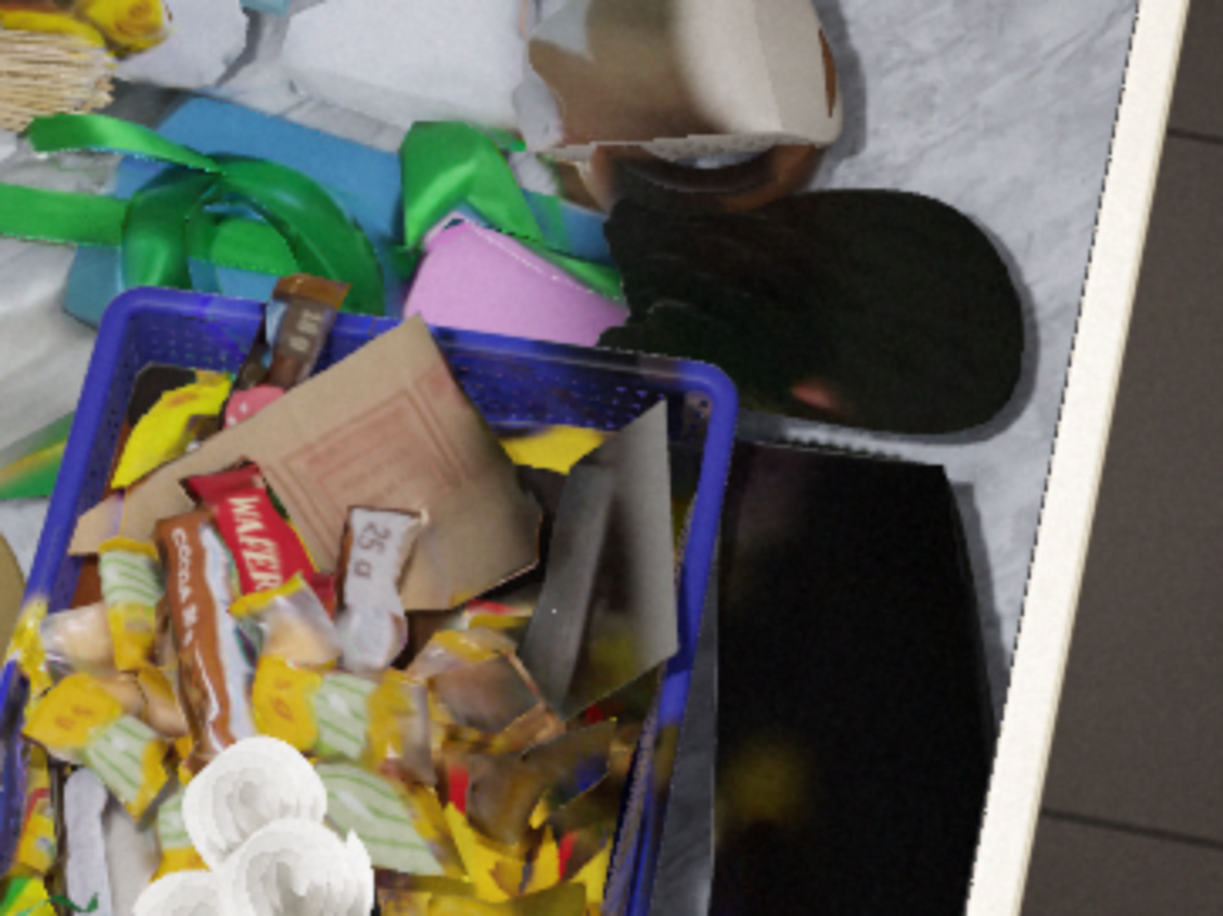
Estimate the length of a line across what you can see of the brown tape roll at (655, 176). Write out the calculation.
Physical span ≈ 9.2 cm
Edge pixels: (582, 180), (822, 180)
Apparent span = 822 - 582 = 240 px
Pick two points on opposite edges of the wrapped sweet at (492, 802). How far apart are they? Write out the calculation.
Physical span ≈ 3.3 cm
Edge pixels: (478, 831), (518, 751)
Apparent span = √((518 - 478)² + (831 - 751)²) = 89 px
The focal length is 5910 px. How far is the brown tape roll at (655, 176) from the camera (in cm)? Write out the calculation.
Distance = focal length × physical span / apparent span = 5910 × 9.2 / 240 = 226.5 cm
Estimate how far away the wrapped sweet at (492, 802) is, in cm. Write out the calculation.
Distance = focal length × physical span / apparent span = 5910 × 3.3 / 89 = 219.1 cm
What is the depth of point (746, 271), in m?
2.234
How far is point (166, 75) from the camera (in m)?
2.298
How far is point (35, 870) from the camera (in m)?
2.089
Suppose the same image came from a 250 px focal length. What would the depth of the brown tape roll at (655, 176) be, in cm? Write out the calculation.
Distance = focal length × physical span / apparent span = 250 × 9.2 / 240 = 9.6 cm
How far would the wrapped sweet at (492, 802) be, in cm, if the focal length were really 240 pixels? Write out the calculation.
Distance = focal length × physical span / apparent span = 240 × 3.3 / 89 = 8.9 cm
